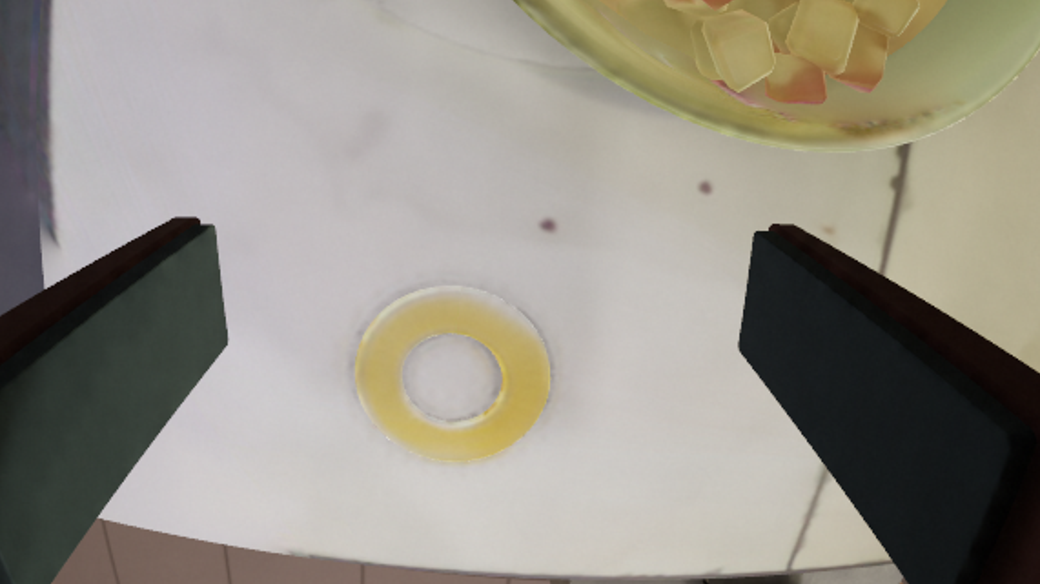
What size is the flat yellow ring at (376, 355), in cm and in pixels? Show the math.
Physical span ≈ 6.9 cm
Opposite edges: (355, 373), (549, 373)
Apparent span = 549 − 355 = 194 px
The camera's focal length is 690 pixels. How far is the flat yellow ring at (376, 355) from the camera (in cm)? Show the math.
Depth = focal length × physical span ÷ apparent span = 690 × 6.9 ÷ 194 = 24.5 cm
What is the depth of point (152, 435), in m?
0.073
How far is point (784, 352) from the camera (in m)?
0.085
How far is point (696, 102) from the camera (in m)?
0.157
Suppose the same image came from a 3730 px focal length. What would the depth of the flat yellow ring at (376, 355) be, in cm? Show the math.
Depth = focal length × physical span ÷ apparent span = 3730 × 6.9 ÷ 194 = 132.7 cm
